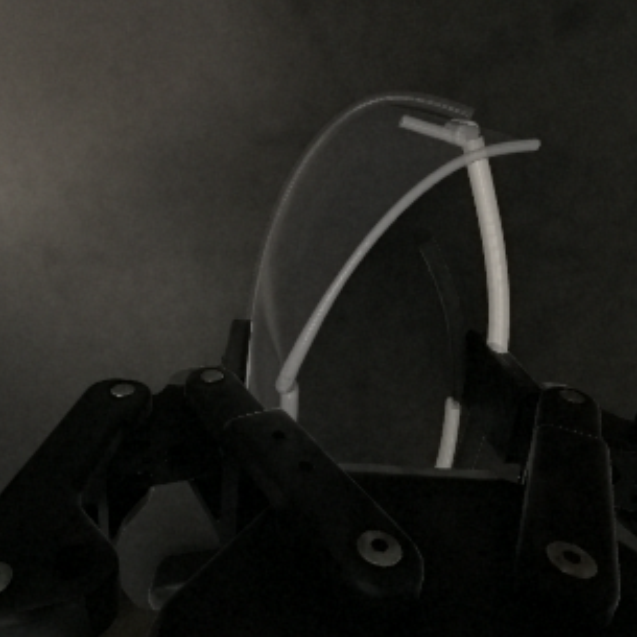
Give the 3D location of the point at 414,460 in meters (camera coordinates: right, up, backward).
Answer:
(0.036, -0.054, -0.215)

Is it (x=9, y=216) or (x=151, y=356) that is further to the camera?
(x=151, y=356)

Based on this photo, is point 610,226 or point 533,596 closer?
point 533,596

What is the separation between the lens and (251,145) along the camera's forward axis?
6.50 inches

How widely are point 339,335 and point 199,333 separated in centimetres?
5.0

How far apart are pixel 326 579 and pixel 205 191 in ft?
0.42

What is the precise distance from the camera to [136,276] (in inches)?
7.02

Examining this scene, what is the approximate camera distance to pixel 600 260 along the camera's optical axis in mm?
189

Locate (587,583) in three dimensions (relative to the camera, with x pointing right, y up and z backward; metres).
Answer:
(0.033, -0.033, -0.072)

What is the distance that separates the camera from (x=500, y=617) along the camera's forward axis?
7.4 cm

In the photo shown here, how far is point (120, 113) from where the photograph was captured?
0.16m

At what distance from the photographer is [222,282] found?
0.18 meters

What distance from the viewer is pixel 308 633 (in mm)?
68

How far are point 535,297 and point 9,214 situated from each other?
18.1 cm

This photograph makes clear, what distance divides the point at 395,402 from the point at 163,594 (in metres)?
0.12

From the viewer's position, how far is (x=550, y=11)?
0.518ft

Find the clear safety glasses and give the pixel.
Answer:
(297,293)

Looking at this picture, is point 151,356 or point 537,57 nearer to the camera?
point 537,57
